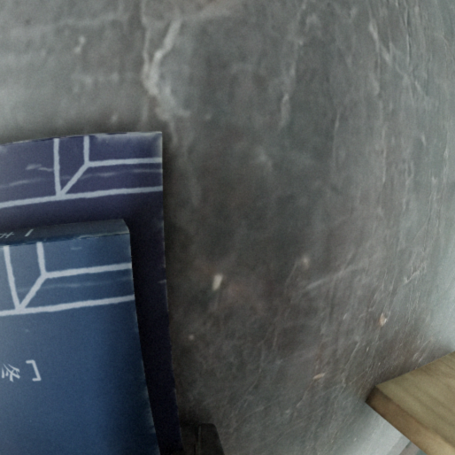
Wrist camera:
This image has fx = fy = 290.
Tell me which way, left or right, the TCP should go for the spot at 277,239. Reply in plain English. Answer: That's right.
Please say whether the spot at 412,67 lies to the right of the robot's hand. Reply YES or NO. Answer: YES
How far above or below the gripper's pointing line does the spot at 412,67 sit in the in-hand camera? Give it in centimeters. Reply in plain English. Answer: Target offset 12.6 cm up.
